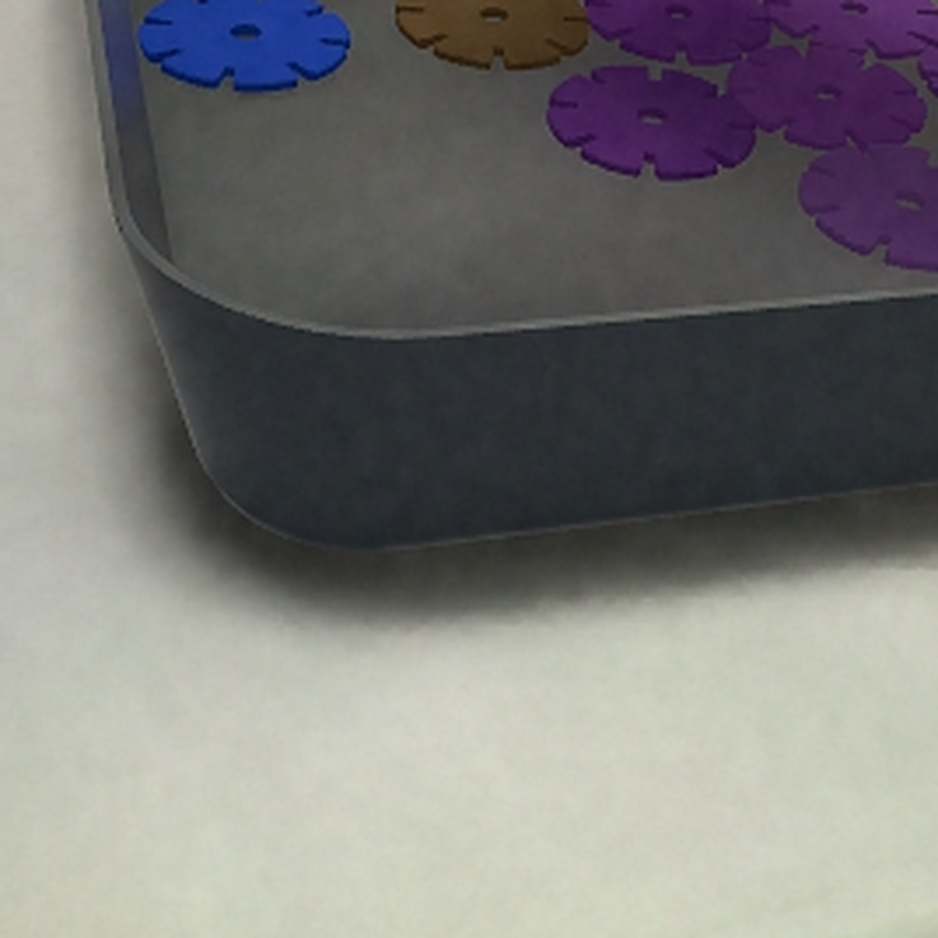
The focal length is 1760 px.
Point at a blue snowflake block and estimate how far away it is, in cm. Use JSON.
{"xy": [187, 22], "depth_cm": 27.8}
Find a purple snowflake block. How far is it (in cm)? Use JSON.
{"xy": [894, 106], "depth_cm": 28.4}
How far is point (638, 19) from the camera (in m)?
0.299
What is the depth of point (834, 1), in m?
0.312
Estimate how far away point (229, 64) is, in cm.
26.9
